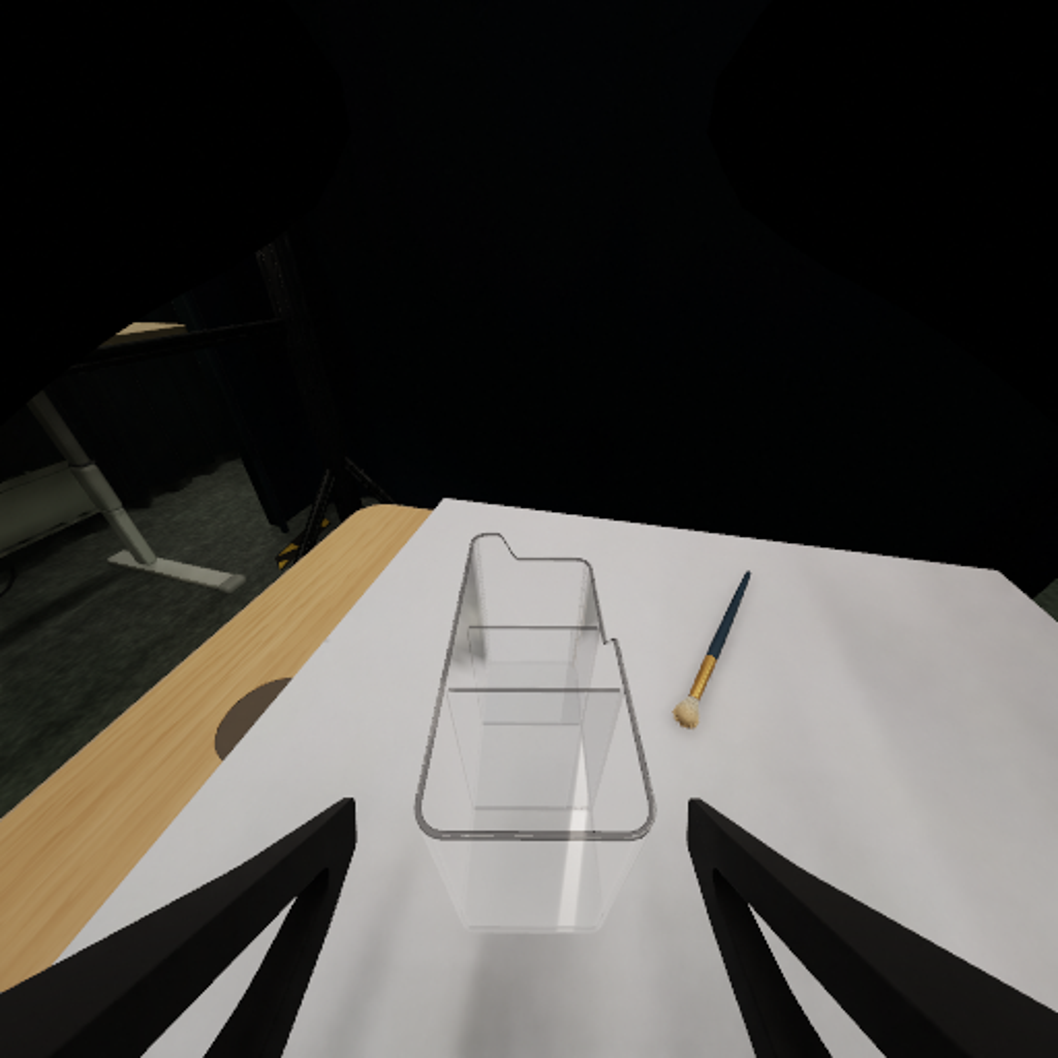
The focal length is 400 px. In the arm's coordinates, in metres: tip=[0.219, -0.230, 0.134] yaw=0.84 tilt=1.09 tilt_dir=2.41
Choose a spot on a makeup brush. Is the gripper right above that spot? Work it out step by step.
Makeup brush: pixel (680, 713)
Spot straight below the gripper: (523, 909)
Offset right in the image ≈ 0.084 m
Offset up in the image ≈ 0.077 m
Image right, in the arm's axes = (cos(yaw), sin(yaw)) = (cos(0.84), sin(0.84)) = (0.667, 0.745)
Image up, in the arm's axes = (-sin(yaw), cos(yaw)) = (-0.745, 0.667)
Move = offset right × image right + offset up × image up = 0.084 × (0.667, 0.745) + 0.077 × (-0.745, 0.667) = (-0.001, 0.114) m
New position = tip + move = (0.219, -0.230) + (-0.001, 0.114) = (0.218, -0.116) m
Length of the move = √((-0.001)² + 0.114²) = 0.114 m
Lined up (within 0.02 m)? 0.114 ≥ 0.02, so no
